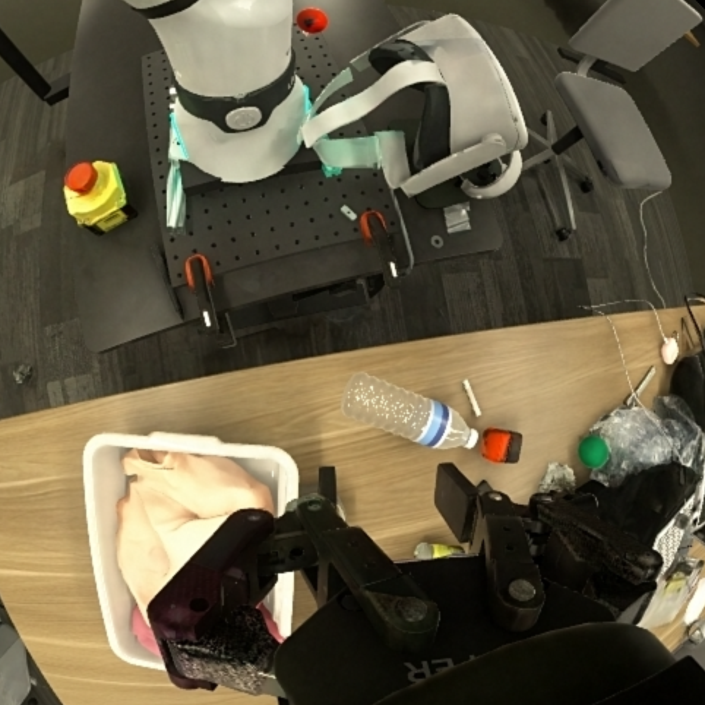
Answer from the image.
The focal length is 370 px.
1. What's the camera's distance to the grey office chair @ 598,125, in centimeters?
It's 93.6cm away.
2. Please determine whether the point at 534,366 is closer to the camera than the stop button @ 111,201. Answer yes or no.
No.
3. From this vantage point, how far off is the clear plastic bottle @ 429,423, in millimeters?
It's roughly 465mm from the lens.
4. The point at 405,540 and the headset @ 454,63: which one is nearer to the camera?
The headset @ 454,63 is closer.
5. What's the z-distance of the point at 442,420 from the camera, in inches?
Looks like 18.5in.
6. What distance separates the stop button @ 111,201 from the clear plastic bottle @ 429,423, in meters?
My estimate is 0.486m.
